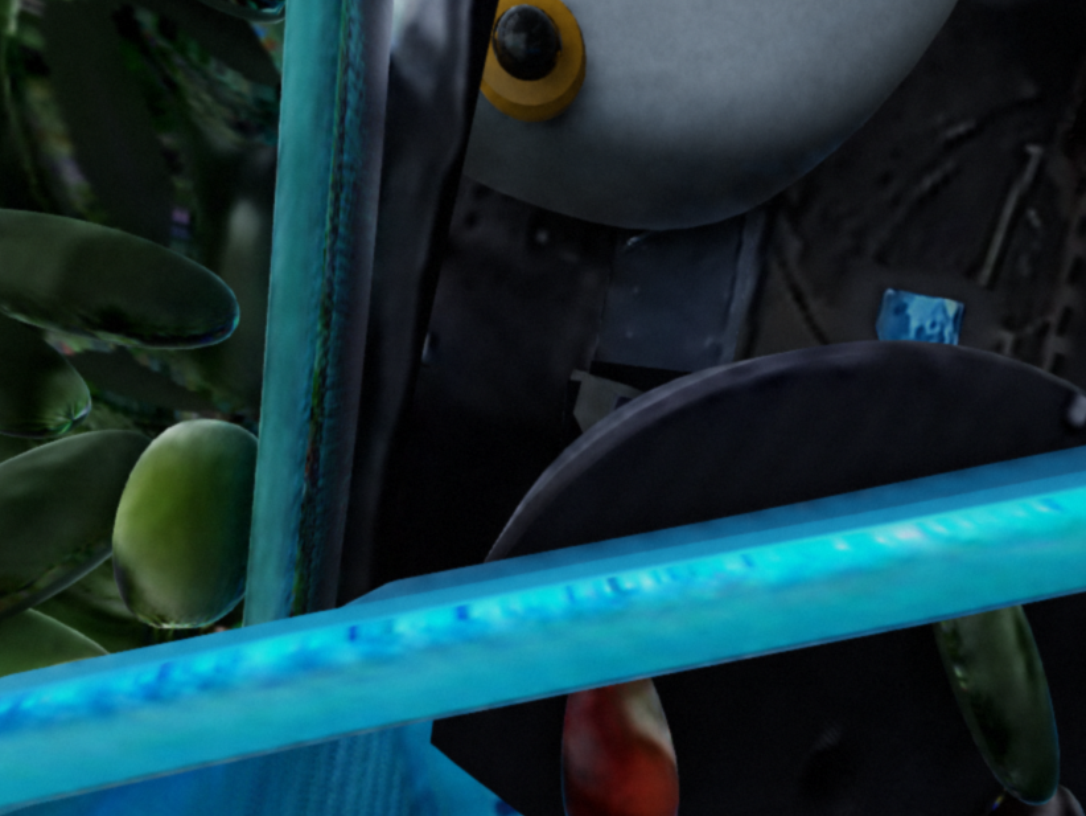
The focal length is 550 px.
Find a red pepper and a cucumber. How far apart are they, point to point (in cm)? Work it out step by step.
Red pepper: at (604, 779), depth ≈ 14.8 cm
Cucumber: at (995, 660), depth ≈ 16.0 cm
Difference in the image plane ≈ 11.7 cm
Depth difference = 16.0 − 14.8 = 1.2 cm
Total distance = √(difference in the image plane² + depth difference²) = √(11.7² + 1.2²) = 11.8 cm
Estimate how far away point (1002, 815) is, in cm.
18.6
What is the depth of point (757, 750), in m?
0.184
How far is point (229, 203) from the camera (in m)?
0.175
